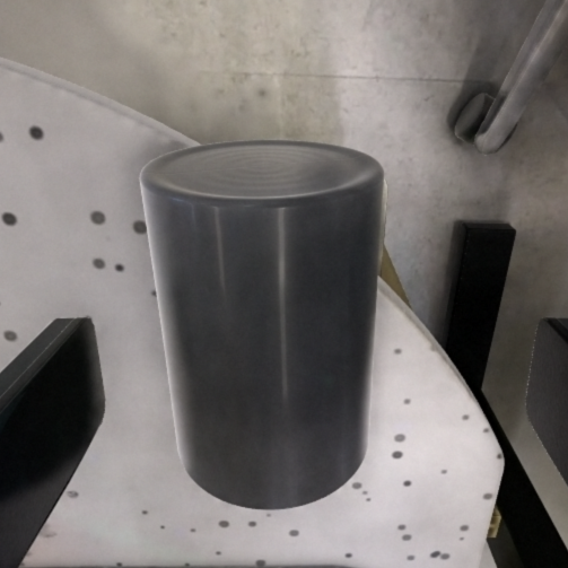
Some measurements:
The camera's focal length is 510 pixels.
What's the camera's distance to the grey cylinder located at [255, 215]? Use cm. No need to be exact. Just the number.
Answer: 7
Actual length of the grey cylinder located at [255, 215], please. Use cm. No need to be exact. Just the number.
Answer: 7
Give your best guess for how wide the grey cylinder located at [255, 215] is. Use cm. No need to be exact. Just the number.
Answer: 4
